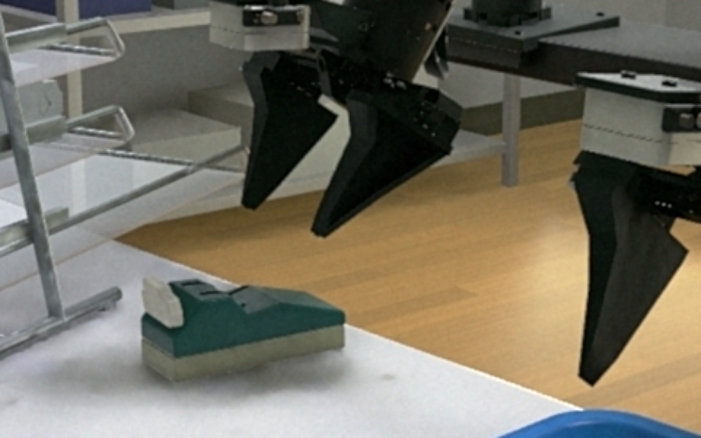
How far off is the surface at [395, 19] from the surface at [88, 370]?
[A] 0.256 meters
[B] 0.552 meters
A

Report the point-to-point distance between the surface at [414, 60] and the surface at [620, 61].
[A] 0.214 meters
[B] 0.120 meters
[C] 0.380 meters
C

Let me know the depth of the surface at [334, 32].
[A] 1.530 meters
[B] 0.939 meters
B

